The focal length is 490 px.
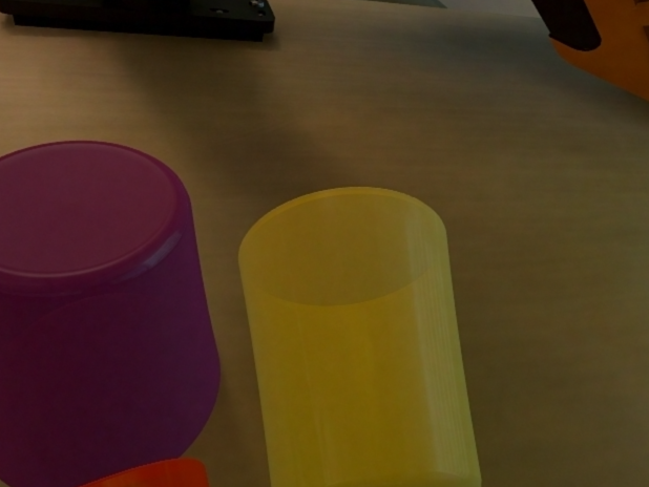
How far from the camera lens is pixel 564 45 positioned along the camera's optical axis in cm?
6.0

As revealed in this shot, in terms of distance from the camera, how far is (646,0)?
49 millimetres

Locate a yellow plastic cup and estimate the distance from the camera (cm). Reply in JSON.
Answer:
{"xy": [406, 425], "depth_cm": 12.4}

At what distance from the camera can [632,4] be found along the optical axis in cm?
4.9

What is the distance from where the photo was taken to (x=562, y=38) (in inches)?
2.30

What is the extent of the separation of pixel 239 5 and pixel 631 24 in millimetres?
400

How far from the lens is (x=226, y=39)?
38.9cm

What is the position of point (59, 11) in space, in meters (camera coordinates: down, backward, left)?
(-0.169, -0.340, 0.190)

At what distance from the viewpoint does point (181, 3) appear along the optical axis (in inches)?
14.43

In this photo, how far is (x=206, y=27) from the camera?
0.374m

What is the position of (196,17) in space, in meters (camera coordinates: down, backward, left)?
(-0.177, -0.367, 0.099)

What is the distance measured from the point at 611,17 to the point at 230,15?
378 millimetres

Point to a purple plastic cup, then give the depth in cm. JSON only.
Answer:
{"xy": [84, 289], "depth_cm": 10.5}

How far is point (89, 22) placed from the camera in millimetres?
354
